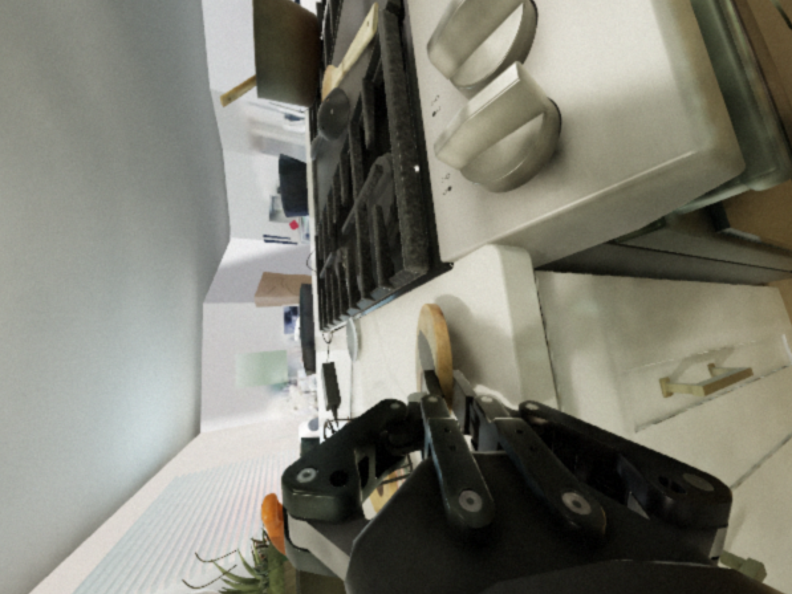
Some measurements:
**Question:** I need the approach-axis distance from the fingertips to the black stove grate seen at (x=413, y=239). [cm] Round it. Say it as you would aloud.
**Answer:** six centimetres

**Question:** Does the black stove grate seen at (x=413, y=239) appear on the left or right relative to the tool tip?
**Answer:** left

